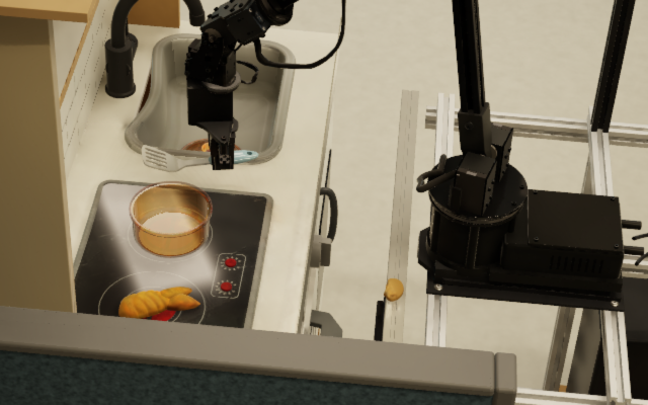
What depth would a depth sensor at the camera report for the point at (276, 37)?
That's 6 feet.

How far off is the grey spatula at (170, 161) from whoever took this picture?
Close to 5 feet.

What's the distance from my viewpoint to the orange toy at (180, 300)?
Its depth is about 5 feet.

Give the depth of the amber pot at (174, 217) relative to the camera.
I'd estimate 6 feet.

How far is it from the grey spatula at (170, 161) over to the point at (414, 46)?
Around 4 feet, point to point.

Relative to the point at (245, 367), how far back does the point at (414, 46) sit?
Roughly 5 feet.

